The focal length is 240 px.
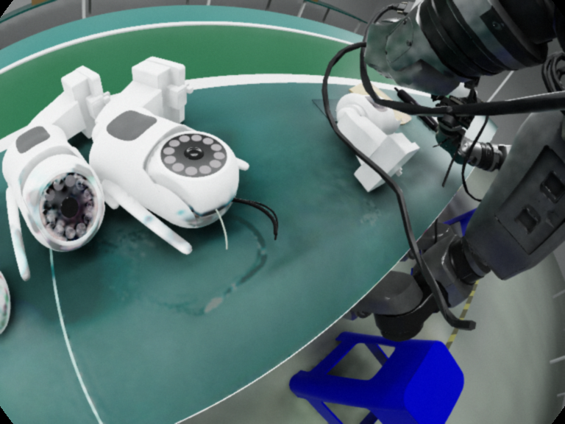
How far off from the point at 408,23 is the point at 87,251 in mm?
305

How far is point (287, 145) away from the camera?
12.74 inches

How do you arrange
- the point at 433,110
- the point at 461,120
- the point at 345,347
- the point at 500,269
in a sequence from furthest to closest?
1. the point at 345,347
2. the point at 461,120
3. the point at 500,269
4. the point at 433,110

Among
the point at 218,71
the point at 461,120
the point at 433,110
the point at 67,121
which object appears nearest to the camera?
the point at 433,110

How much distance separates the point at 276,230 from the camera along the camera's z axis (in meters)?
0.196

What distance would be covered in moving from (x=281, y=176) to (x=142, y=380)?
26.0cm

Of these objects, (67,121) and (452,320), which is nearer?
(452,320)

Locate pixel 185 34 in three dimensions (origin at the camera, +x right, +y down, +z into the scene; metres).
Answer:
(-0.270, -0.492, 0.485)

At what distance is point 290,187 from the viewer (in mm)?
282

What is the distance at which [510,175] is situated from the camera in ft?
0.640

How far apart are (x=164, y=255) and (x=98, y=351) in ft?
0.352

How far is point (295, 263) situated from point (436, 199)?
0.333 metres

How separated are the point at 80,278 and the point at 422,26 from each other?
310mm

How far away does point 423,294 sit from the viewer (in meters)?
0.344

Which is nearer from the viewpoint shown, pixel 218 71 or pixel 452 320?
pixel 452 320

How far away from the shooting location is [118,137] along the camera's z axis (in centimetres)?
15.6

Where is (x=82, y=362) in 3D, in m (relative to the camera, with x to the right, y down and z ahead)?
(-0.162, 0.122, 0.114)

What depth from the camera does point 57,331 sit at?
0.380 feet

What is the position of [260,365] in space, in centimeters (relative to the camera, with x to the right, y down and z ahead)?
(-1.8, 12.6, 16.6)

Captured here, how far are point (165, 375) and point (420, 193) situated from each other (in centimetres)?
44.6

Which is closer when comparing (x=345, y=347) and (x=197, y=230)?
(x=197, y=230)

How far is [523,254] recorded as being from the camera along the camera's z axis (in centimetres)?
19.0

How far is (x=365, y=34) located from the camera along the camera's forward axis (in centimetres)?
20.6
